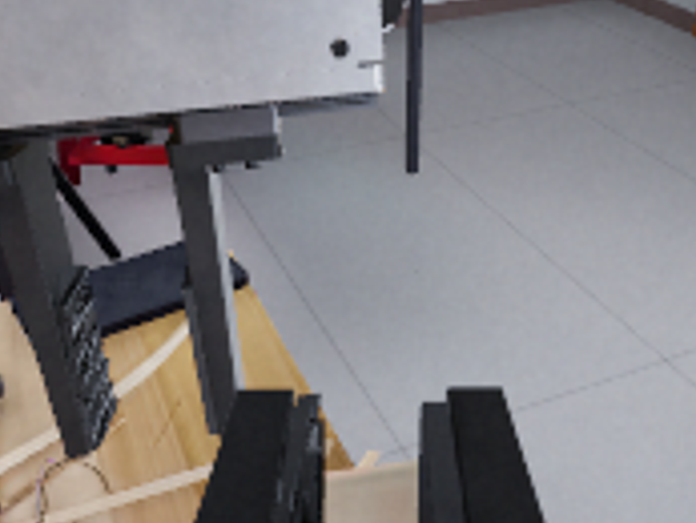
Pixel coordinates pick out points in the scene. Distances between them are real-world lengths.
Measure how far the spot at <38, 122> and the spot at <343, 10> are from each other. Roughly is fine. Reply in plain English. 7 cm or so.
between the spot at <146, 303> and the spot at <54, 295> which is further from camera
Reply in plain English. That's the spot at <146, 303>.
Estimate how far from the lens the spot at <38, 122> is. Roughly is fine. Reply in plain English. It's about 19 cm away.
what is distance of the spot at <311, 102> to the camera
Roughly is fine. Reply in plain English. 20 cm from the camera.
